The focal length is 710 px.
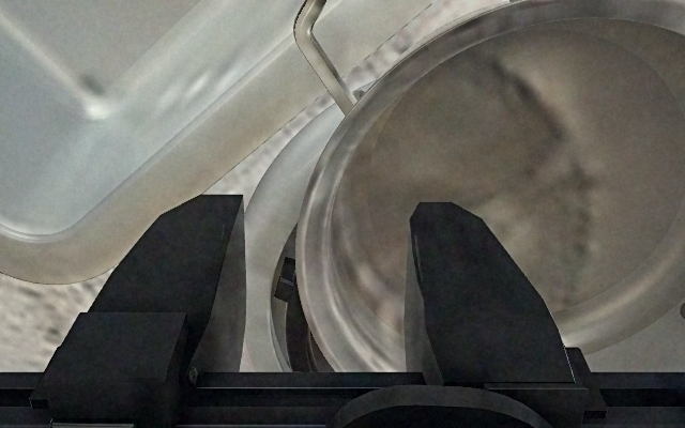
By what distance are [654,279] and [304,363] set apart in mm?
88

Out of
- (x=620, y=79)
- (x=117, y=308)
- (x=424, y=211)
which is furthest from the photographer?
(x=620, y=79)

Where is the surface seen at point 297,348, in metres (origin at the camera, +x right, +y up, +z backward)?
(-0.012, -0.034, -0.181)

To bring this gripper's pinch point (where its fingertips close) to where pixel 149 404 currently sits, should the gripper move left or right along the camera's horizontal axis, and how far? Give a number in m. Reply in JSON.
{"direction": "left", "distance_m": 0.019}

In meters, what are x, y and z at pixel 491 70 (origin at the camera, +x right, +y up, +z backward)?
(0.030, 0.029, -0.144)

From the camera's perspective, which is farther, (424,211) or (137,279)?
(424,211)

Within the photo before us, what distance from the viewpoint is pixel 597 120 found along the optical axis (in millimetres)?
149

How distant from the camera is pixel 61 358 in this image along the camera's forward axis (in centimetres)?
8.4

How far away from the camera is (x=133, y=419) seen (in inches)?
3.28

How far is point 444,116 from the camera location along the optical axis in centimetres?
14.9

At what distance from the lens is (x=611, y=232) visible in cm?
16.2

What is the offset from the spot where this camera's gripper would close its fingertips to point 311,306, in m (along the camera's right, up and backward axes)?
(-0.003, -0.010, -0.004)

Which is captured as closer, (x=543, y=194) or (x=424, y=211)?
(x=424, y=211)

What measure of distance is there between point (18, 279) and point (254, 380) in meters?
0.13

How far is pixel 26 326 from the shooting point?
0.660 feet

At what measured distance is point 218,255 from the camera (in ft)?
0.35

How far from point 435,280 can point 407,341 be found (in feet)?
0.07

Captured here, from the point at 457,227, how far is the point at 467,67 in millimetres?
42

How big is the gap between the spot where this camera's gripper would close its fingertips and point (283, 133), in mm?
50

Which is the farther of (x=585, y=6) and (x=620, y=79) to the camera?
(x=620, y=79)

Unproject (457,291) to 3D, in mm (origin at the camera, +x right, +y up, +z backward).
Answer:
(16, -11, -100)

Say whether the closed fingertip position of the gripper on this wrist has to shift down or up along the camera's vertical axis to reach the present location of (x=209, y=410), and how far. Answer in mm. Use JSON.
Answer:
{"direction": "down", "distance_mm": 17}

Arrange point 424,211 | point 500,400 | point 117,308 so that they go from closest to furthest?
point 500,400 → point 117,308 → point 424,211

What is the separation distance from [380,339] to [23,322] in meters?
0.11

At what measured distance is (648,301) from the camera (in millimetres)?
167

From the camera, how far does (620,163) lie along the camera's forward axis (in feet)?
0.50

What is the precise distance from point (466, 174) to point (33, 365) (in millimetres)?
139
